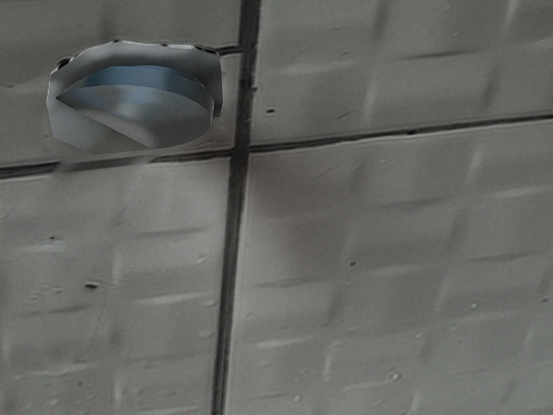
- viewer distance to the spot at (278, 157): 59.4 centimetres
- d(the spot at (278, 157), the spot at (194, 255)): 5.4 centimetres
- measured distance the spot at (225, 259) to the spot at (5, 323): 7.2 centimetres
- the spot at (393, 228) camera depth: 63.9 centimetres
- measured depth of the spot at (194, 255): 63.2 centimetres
- line length the spot at (78, 300) to the spot at (199, 195): 6.3 centimetres
- distance camera to the spot at (5, 323): 64.6 centimetres
